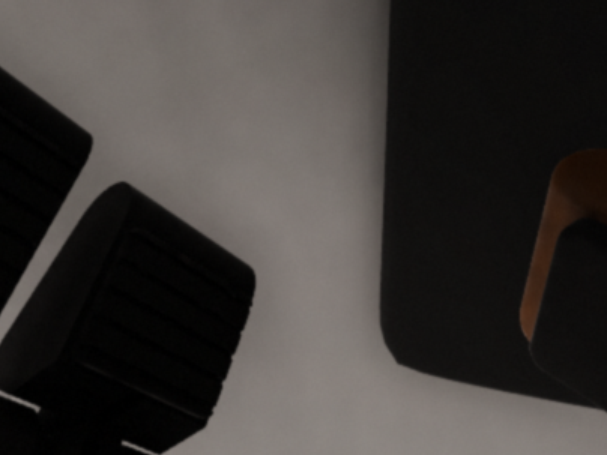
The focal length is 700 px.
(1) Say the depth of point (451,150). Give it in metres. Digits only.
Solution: 0.107
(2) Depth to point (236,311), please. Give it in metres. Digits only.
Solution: 0.095
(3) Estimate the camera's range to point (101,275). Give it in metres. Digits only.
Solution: 0.084
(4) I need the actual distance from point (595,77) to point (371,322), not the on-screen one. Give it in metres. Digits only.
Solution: 0.058
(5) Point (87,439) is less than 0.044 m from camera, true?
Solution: no
